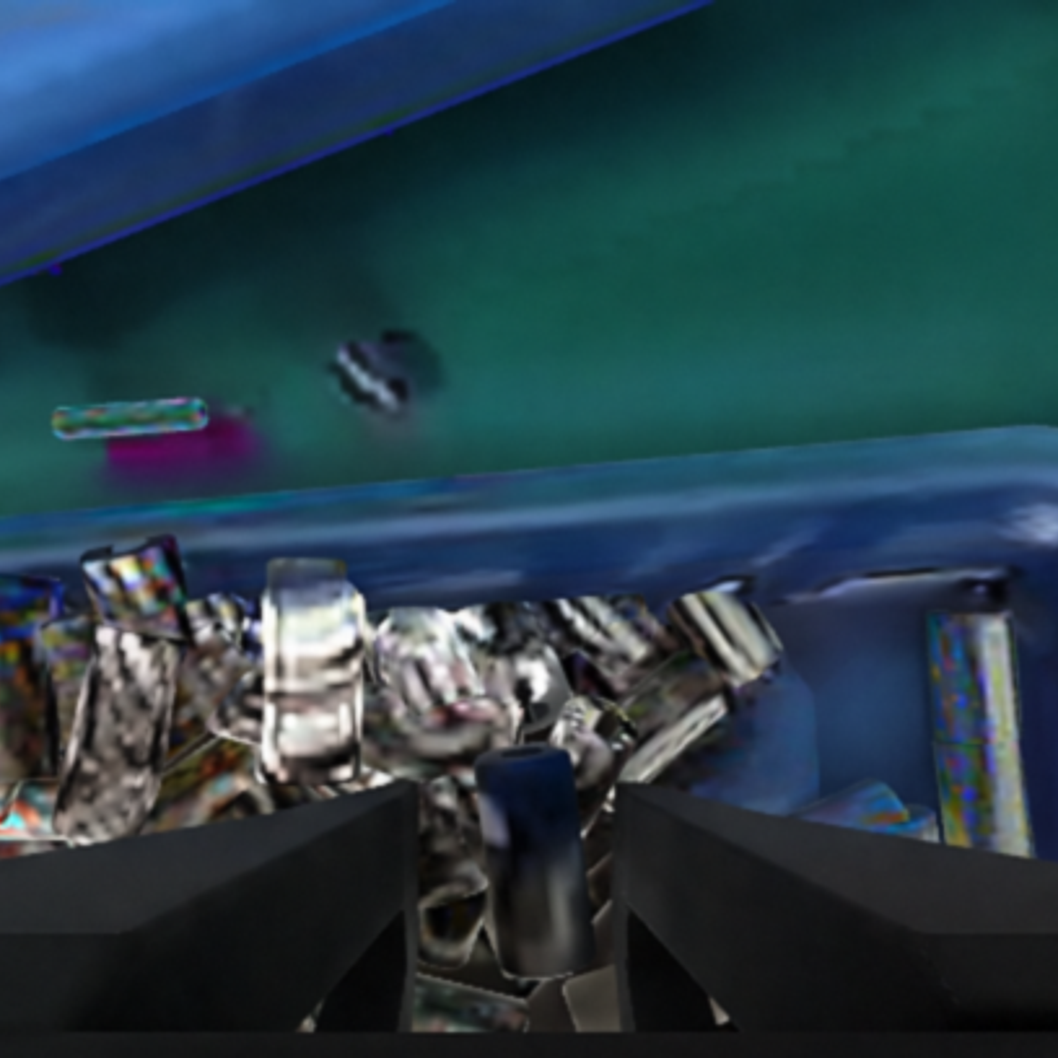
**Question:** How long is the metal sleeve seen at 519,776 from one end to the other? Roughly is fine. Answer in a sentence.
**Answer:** It's 2 centimeters long.

